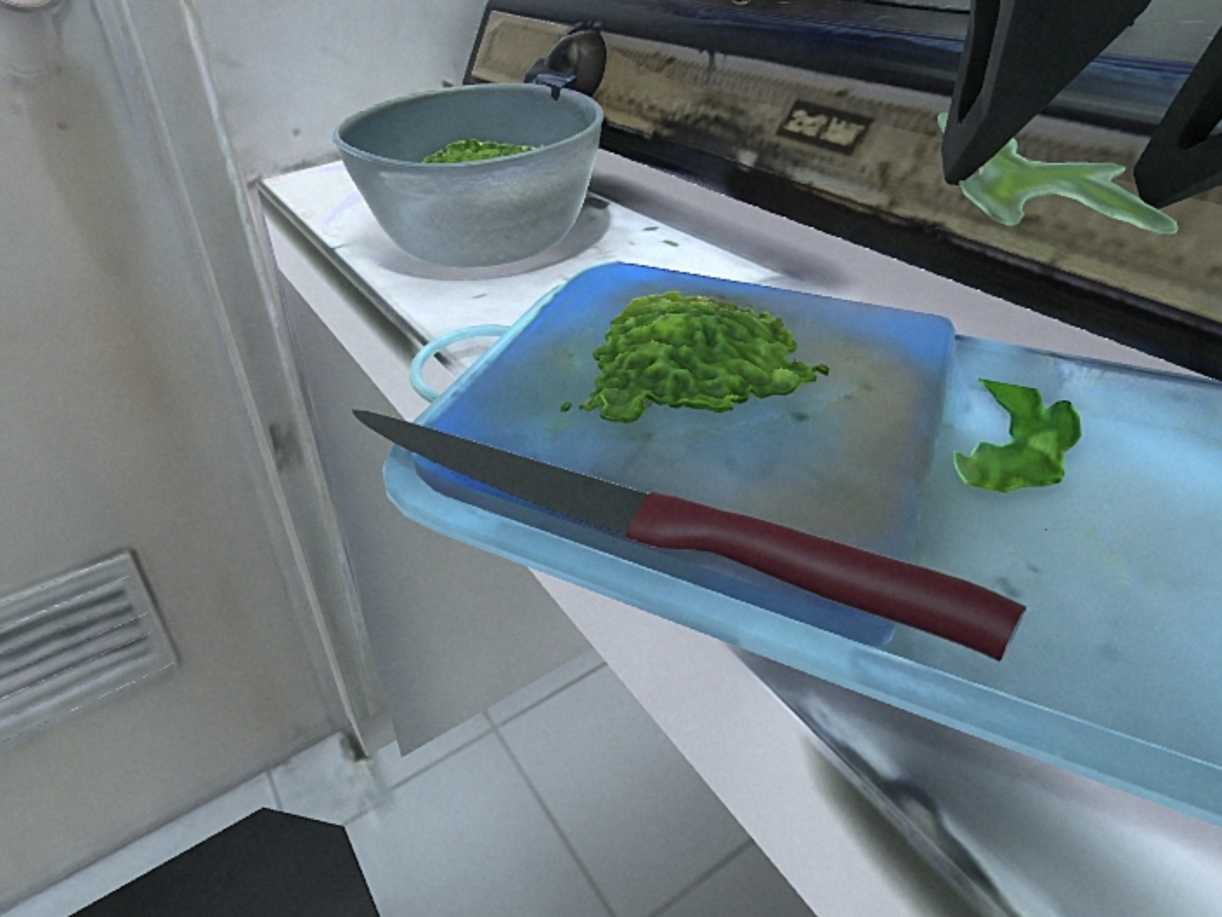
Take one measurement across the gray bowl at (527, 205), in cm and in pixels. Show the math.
True size ≈ 13.7 cm
Opposite edges: (350, 175), (591, 175)
Apparent size = 591 − 350 = 241 px
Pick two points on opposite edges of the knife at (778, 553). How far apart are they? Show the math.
True size ≈ 21.6 cm
Opposite edges: (353, 413), (1015, 631)
Apparent size = √((1015 − 353)² + (631 − 413)²) = 697 px
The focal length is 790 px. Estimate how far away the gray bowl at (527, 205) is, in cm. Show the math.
Distance from the camera = focal length × true size ÷ apparent size = 790 × 13.7 ÷ 241 = 44.9 cm
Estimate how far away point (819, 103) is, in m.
0.397
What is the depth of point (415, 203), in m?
0.427
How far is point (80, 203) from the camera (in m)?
0.654
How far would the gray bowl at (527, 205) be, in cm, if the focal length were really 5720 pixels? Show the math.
Distance from the camera = focal length × true size ÷ apparent size = 5720 × 13.7 ÷ 241 = 325.2 cm
